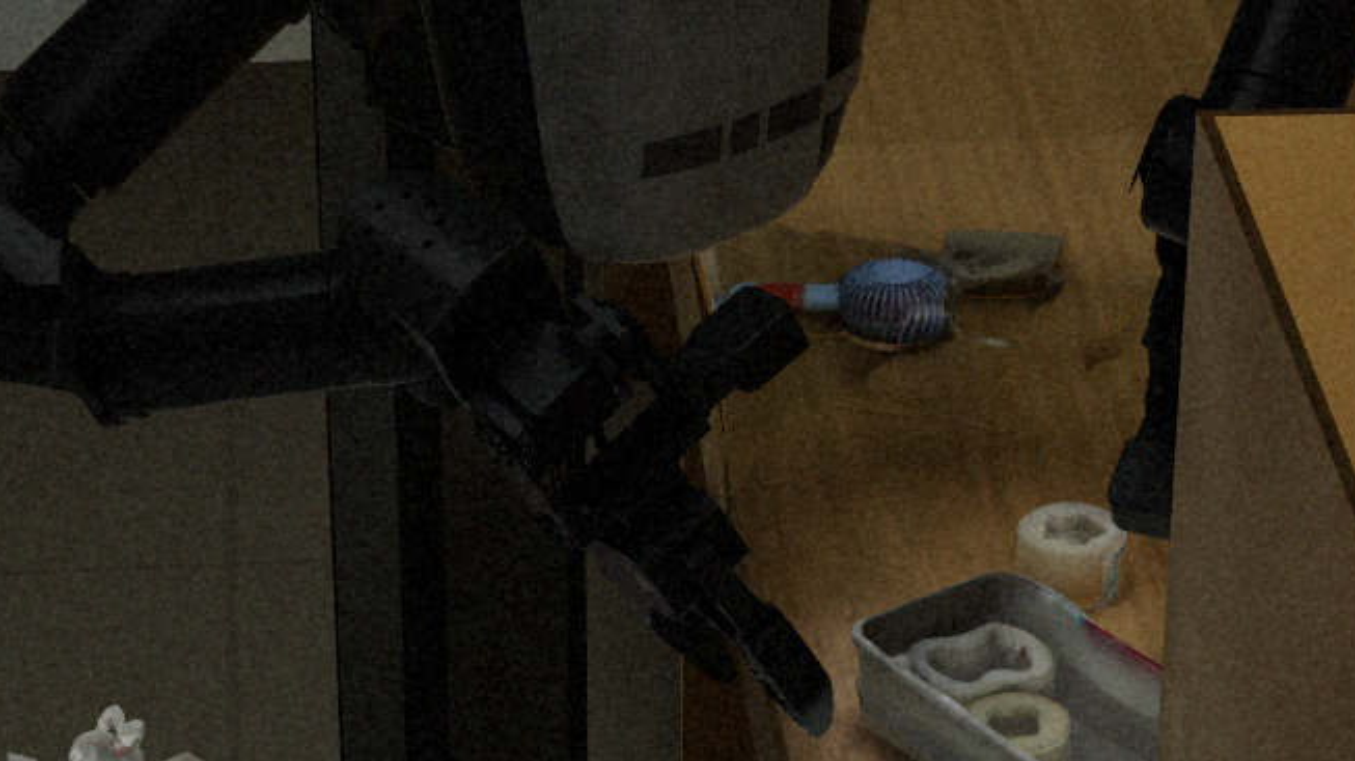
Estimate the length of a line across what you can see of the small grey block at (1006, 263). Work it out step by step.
Actual size: about 8.3 cm
Endpoints: (939, 263), (1059, 263)
Size in the image = 1059 - 939 = 120 px
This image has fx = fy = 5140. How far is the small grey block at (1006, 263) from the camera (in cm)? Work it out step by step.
Depth = focal length * actual size / size in the image = 5140 * 8.3 / 120 = 355.5 cm
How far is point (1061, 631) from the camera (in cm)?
305.9
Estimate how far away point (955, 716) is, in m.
2.96
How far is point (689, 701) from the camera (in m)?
4.16
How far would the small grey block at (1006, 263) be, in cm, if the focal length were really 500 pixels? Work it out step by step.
Depth = focal length * actual size / size in the image = 500 * 8.3 / 120 = 34.6 cm
